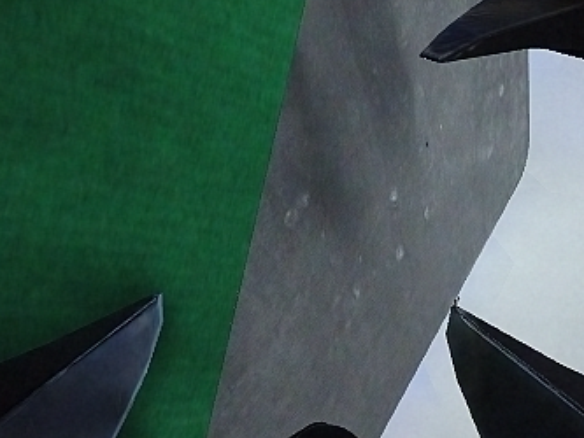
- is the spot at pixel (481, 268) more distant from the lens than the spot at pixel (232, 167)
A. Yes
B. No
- A
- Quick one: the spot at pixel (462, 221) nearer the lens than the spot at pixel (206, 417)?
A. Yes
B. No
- B
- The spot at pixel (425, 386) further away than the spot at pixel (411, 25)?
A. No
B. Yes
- B
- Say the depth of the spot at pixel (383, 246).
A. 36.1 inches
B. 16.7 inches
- B
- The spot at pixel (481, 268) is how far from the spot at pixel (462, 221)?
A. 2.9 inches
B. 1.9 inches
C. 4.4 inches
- C
